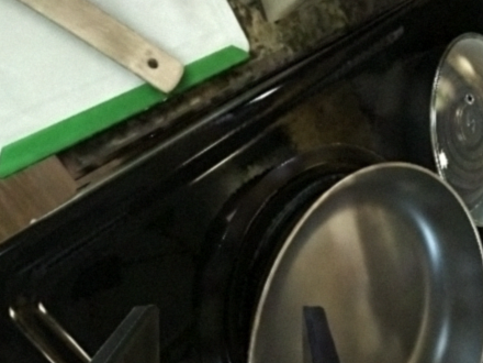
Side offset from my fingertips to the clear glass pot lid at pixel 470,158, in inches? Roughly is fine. Probably 8 inches to the right.
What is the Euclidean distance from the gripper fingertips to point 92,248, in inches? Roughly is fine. Distance is 4 inches.
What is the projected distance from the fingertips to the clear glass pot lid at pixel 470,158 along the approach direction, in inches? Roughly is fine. I'd say 7 inches.
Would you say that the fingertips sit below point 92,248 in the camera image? Yes.
